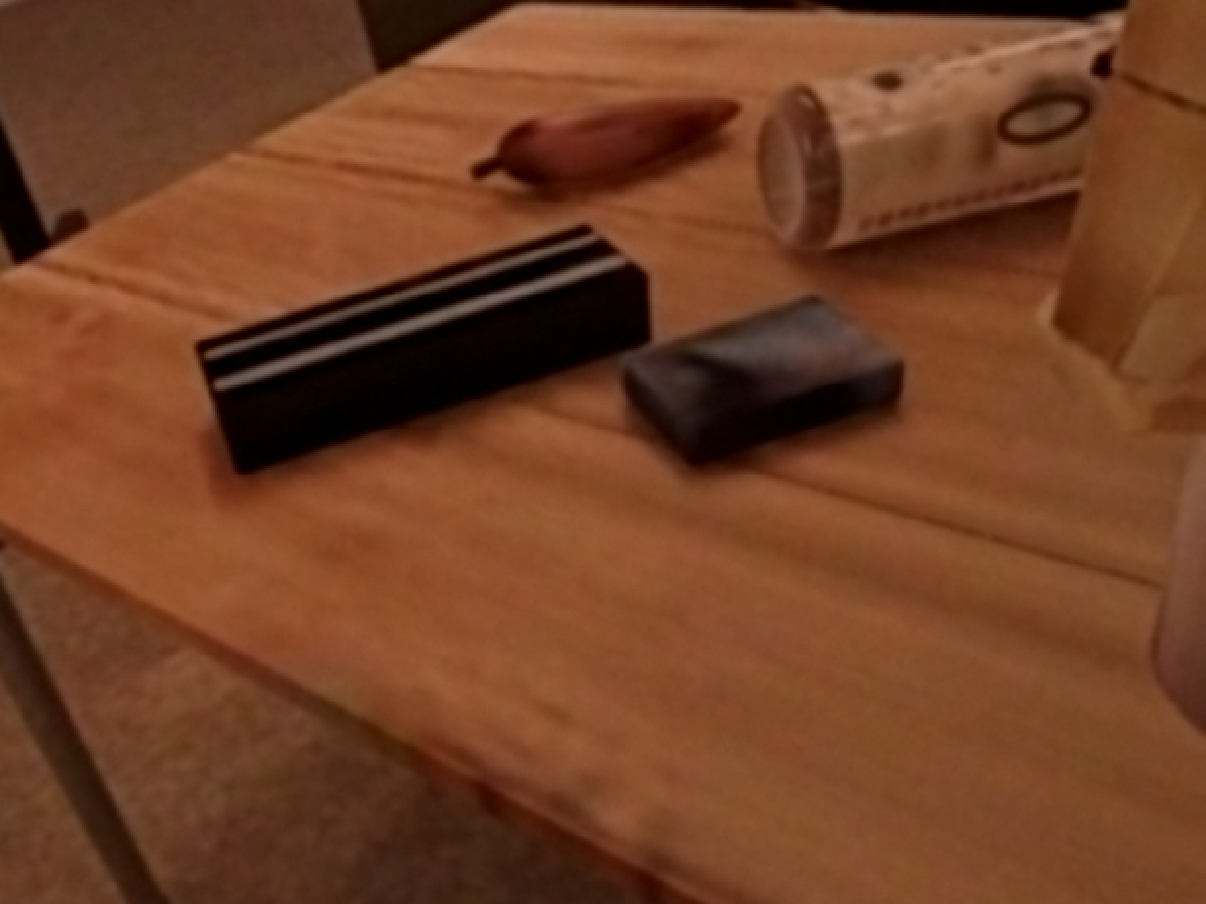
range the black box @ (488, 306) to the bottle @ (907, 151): 6.7 inches.
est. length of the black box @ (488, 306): 6.4 inches.
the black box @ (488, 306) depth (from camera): 15.9 inches.
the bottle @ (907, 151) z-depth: 16.3 inches.
